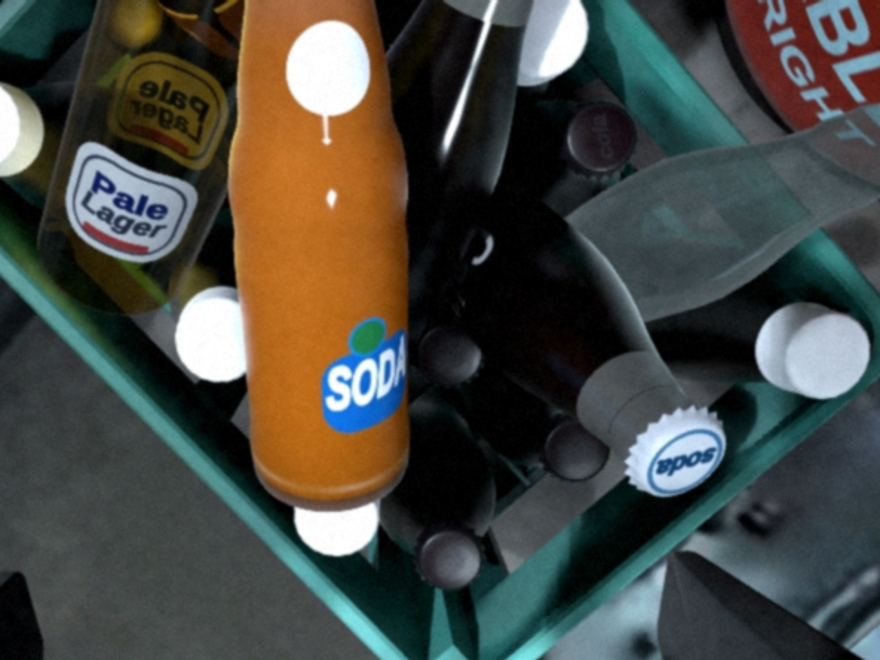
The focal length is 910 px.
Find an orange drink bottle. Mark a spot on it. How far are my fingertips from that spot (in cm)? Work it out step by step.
Where the fingertips would meet: pixel (344, 599), depth: about 11.4 cm
Orange drink bottle: pixel (345, 417), depth: about 28.0 cm
Ahead = object depth - fingertip depth = 28.0 - 11.4 = 16.6 cm
Right of the fingertips: about 0.3 cm
Down from the fingertips: about -1.2 cm
Total distance = sqrt(ahead^2 + right^2 + down^2) = sqrt(16.6^2 + 0.3^2 + (-1.2)^2) = 16.6 cm
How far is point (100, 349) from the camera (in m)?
0.337
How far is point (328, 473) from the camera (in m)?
0.292
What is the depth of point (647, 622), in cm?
59.0
